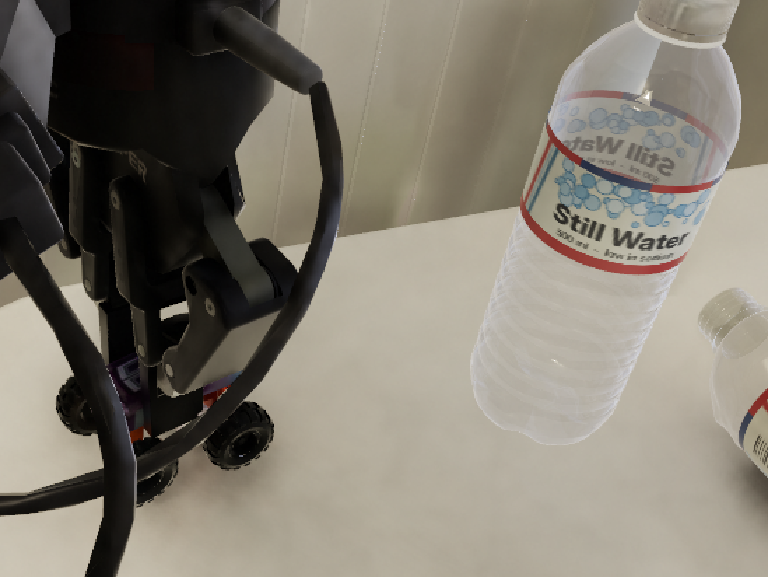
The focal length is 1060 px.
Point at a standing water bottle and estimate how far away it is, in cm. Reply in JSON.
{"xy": [627, 226], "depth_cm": 36.6}
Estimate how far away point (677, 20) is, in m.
0.339
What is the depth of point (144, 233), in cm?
31.3
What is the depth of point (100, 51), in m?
0.259
